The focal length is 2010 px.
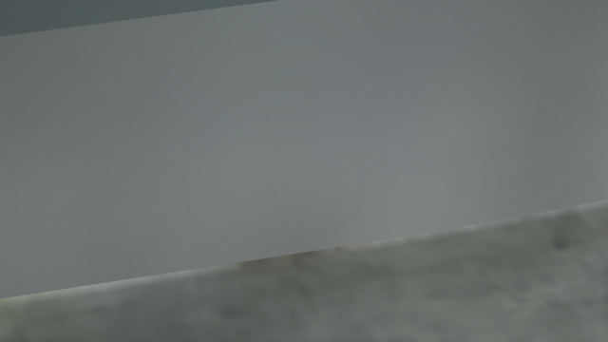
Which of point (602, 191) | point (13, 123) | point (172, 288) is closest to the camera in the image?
point (13, 123)

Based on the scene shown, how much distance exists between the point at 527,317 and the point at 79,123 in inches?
11.49

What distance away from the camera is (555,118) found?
122.3cm

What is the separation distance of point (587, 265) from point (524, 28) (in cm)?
15.8

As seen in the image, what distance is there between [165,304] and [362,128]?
155mm

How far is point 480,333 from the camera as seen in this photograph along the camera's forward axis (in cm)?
117.9

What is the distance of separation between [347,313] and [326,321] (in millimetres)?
15

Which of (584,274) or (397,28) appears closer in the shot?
(397,28)

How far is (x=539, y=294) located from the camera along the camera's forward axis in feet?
3.963

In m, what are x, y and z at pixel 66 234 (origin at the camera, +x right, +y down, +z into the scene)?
(-0.137, 0.036, 1.157)

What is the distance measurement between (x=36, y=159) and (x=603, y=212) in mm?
372

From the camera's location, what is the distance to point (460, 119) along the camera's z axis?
1.198 metres

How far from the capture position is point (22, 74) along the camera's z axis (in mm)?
1086

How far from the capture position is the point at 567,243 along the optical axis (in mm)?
1245

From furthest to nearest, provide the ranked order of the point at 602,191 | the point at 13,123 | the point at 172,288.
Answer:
the point at 602,191
the point at 172,288
the point at 13,123

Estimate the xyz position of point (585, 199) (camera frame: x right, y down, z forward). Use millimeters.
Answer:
(178, 18, 1271)

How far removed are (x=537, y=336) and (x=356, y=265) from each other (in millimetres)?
118

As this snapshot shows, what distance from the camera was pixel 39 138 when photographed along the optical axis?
1.113 m

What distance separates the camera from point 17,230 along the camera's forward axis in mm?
1145

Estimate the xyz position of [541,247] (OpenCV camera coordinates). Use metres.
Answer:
(0.147, 0.047, 1.240)

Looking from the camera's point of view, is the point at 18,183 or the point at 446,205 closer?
the point at 18,183

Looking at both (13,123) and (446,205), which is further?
(446,205)

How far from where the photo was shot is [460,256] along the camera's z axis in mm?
1229
